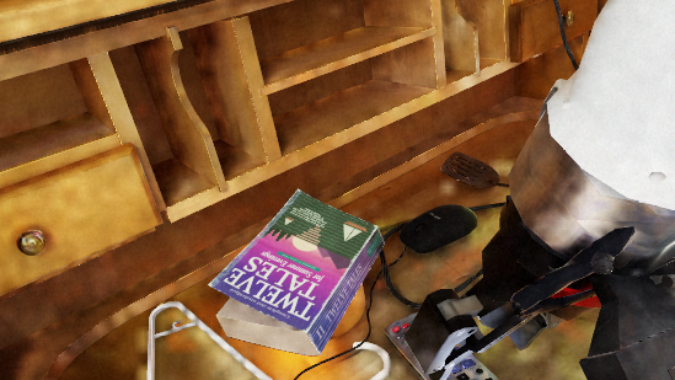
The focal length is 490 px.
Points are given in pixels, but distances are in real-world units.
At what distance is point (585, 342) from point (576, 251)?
0.281 meters

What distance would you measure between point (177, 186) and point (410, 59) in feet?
1.205

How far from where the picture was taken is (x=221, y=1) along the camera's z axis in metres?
0.468

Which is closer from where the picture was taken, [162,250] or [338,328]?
[338,328]

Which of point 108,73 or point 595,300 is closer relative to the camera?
point 595,300

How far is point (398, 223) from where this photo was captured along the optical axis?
0.694m

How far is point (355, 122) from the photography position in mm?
617

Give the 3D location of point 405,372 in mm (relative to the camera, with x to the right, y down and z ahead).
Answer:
(63, 170, 463)

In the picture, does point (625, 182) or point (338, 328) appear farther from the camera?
point (338, 328)

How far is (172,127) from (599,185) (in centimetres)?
47.5

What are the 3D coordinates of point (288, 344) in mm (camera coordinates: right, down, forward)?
(-44, 138, 442)

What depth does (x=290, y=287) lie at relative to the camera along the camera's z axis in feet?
1.517

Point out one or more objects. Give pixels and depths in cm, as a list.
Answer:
- book [310,278]: 47.4 cm
- spatula [483,175]: 75.5 cm
- black computer mouse [444,230]: 61.8 cm

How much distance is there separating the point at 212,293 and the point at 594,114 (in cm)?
52.6

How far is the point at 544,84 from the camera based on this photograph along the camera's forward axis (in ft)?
3.114

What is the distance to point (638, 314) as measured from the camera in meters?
0.214

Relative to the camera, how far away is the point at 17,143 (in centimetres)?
47.7

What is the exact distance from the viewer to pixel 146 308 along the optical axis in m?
0.617
